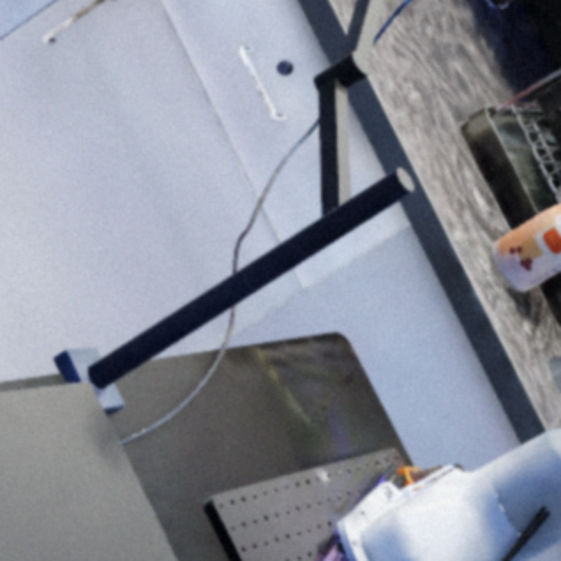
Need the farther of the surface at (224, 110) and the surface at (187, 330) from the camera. surface at (224, 110)
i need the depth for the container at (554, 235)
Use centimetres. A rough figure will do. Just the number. 428
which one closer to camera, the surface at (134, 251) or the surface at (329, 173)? surface at (329, 173)
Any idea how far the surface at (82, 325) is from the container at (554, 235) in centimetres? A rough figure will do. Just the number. 63
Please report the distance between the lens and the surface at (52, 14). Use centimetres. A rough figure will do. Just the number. 453
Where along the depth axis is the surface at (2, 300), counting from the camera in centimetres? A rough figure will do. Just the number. 456
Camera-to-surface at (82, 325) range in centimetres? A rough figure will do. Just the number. 451
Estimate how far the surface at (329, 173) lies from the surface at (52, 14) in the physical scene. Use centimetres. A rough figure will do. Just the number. 113
